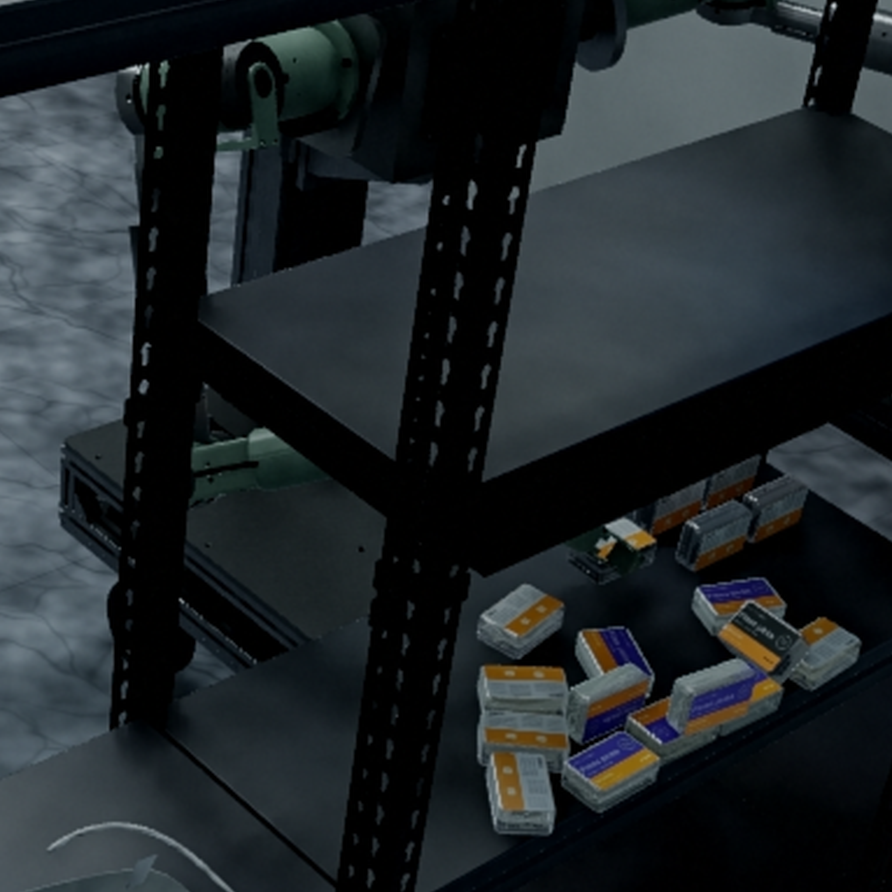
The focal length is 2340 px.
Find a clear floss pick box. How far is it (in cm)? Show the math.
Position in the image: (599, 704)
Endpoints: (568, 719), (647, 685)
Size in pixels = sqrt((647 - 568)^2 + (719 - 685)^2) = 86 px
True size ≈ 9.0 cm
Depth = focal length * true size / size in pixels = 2340 * 9.0 / 86 = 244.9 cm
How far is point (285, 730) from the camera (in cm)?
229.4
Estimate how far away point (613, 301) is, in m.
2.14
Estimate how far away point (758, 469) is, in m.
2.81
